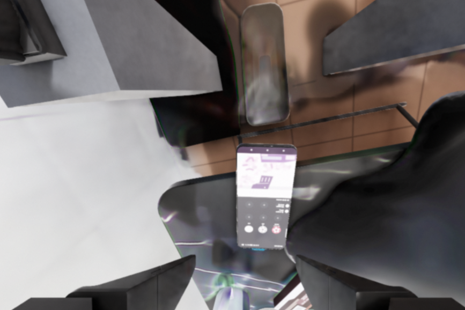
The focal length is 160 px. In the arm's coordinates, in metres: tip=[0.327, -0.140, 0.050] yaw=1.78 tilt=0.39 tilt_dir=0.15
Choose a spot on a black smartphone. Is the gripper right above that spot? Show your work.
Black smartphone: pixel (257, 217)
Going straight down, the gripper lands at: (248, 200)
Gap right in the image ≈ 0.013 m
Gap up in the image ≈ -0.027 m
Image right, in the arm's axes = (cos(yaw), sin(yaw)) = (cos(1.78), sin(1.78)) = (-0.208, 0.978)
Image up, in the arm's axes = (-sin(yaw), cos(yaw)) = (-0.978, -0.208)
Move = gap right * image right + gap up * image up = 0.013 * (-0.208, 0.978) + (-0.027) * (-0.978, -0.208) = (0.024, 0.018) m
Target = tip + move = (0.327, -0.140) + (0.024, 0.018) = (0.351, -0.122) m
Distance to move = sqrt(0.024^2 + 0.018^2) = 0.030 m
Lined up (within 0.02 m)? 0.030 >= 0.02, so no
